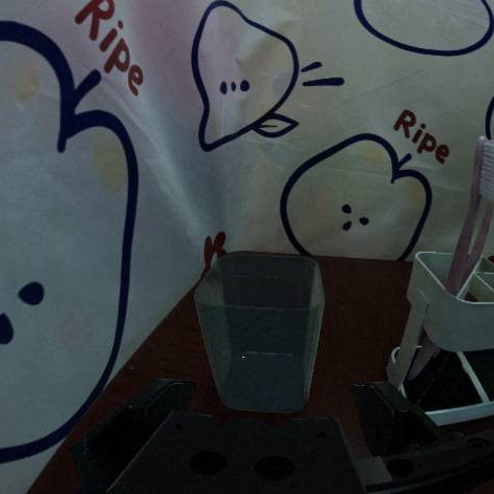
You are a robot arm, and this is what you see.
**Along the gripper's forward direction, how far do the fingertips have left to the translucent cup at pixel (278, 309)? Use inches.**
0.4 in.

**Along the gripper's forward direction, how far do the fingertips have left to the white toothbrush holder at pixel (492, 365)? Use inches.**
2.5 in.

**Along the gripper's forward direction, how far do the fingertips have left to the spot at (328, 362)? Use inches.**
4.3 in.

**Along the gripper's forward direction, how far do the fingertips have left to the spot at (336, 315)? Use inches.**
7.1 in.

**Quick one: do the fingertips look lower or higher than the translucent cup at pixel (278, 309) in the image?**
In the image, the fingertips appear lower than the translucent cup at pixel (278, 309).

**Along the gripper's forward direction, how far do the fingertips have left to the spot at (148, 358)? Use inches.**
3.9 in.

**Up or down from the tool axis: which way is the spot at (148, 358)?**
Move down.

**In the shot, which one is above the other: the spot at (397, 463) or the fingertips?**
The fingertips appear above the spot at (397, 463) in the shot.

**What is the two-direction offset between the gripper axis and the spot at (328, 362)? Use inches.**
You'd move 1.9 in right and 1.0 in down.

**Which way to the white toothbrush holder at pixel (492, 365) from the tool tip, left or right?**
Confirmed: right.

